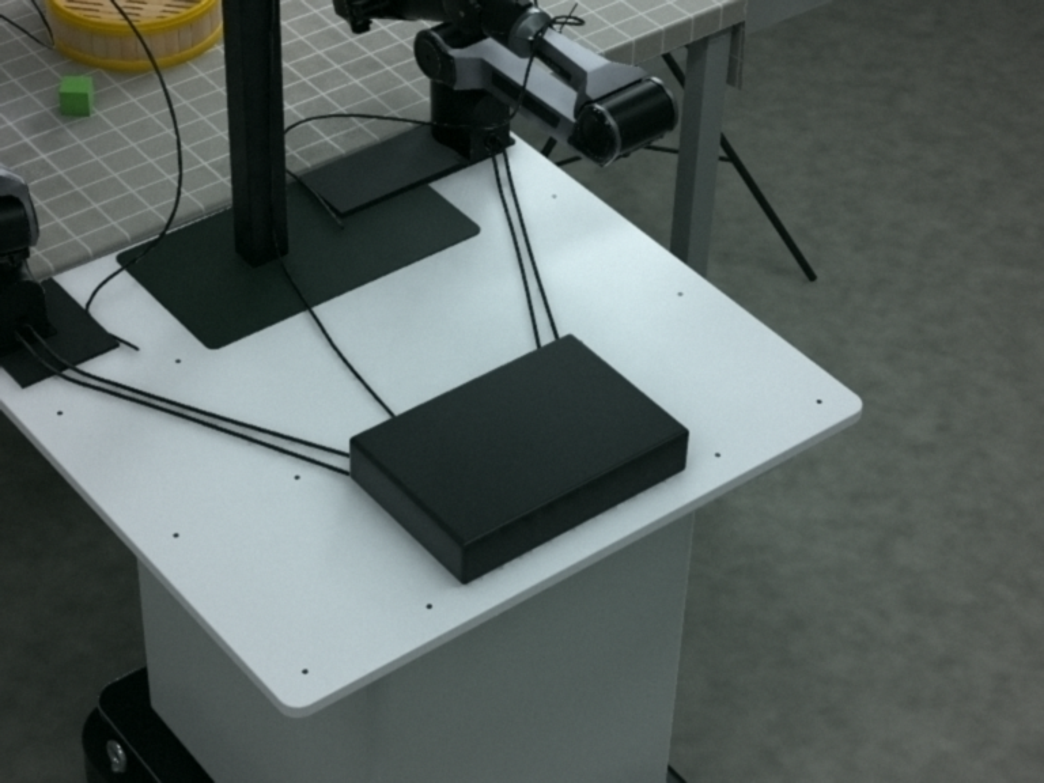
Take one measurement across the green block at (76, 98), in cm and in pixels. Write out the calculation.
Physical span ≈ 4.7 cm
Edges: (76, 76), (76, 116)
Span in pixels = 116 - 76 = 40 px
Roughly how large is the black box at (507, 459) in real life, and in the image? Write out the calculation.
Physical span ≈ 28.6 cm
Edges: (393, 519), (639, 390)
Span in pixels = sqrt((639 - 393)^2 + (519 - 390)^2) = 278 px
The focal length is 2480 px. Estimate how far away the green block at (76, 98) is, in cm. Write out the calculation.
Distance from the camera = focal length * physical span / span in pixels = 2480 * 4.7 / 40 = 291.4 cm
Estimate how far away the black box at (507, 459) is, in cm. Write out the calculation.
Distance from the camera = focal length * physical span / span in pixels = 2480 * 28.6 / 278 = 255.1 cm
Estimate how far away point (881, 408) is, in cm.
370.4
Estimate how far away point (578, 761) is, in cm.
272.6
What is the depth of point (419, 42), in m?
2.797
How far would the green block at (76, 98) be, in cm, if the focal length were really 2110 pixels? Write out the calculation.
Distance from the camera = focal length * physical span / span in pixels = 2110 * 4.7 / 40 = 247.9 cm
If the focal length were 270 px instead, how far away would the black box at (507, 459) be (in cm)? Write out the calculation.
Distance from the camera = focal length * physical span / span in pixels = 270 * 28.6 / 278 = 27.8 cm
